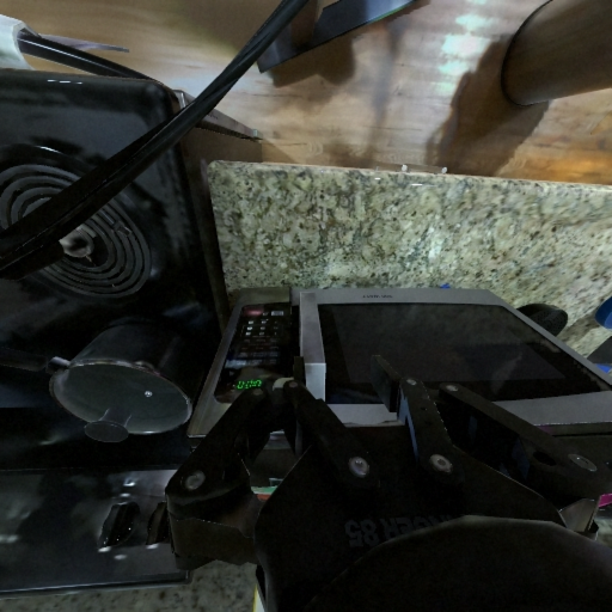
After going 8.1 cm forward, am I still short of the pot lid at column 101, row 390?
yes
You're trying to reach the dark pot at column 171, row 347. Move left or right?
left
Tell me which way, left or right, the TCP should go for the surface at column 46, row 188.
left
